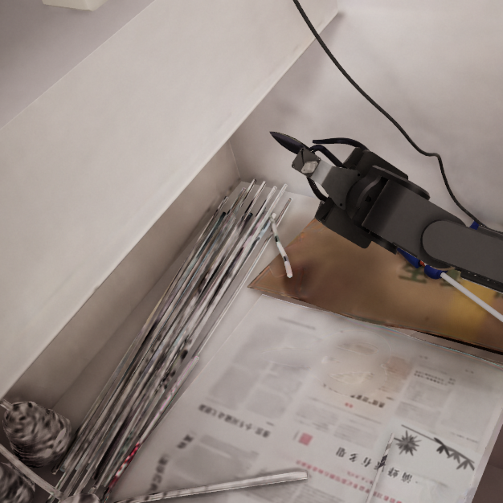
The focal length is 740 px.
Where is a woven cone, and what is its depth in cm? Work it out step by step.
Pixel: (36, 427)
Opposite edges: (6, 436), (69, 421)
Apparent size = √((69 − 6)² + (436 − 421)²) = 65 px
True size ≈ 7.7 cm
Depth = focal length × true size ÷ apparent size = 740 × 7.7 ÷ 65 = 87.7 cm
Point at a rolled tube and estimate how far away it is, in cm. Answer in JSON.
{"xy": [281, 192], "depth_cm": 117.8}
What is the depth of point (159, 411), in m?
0.93
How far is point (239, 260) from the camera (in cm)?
108.8
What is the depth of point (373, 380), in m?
0.92
